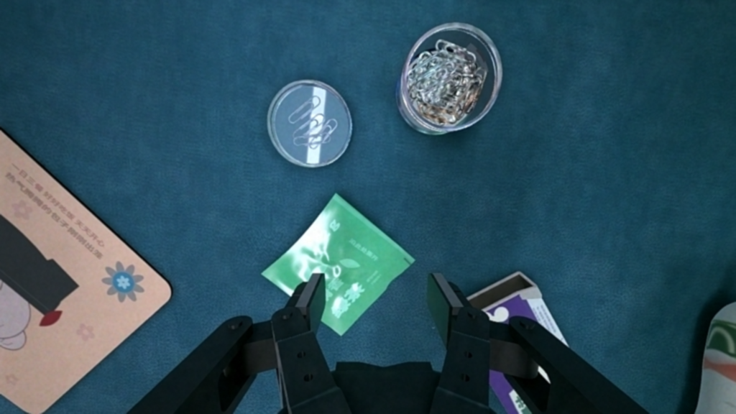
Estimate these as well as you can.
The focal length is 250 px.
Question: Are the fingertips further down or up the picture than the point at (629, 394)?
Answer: Up

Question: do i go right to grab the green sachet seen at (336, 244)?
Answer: Nope

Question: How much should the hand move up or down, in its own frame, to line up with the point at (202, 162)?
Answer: Up: 7 centimeters

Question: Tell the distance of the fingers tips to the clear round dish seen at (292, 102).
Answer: About 14 centimeters

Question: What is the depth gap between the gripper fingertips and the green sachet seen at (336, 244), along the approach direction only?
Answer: About 5 centimeters

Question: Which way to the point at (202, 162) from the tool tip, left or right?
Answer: Left

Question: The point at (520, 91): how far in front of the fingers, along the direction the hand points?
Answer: About 6 centimeters

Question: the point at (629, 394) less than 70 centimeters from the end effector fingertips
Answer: Yep

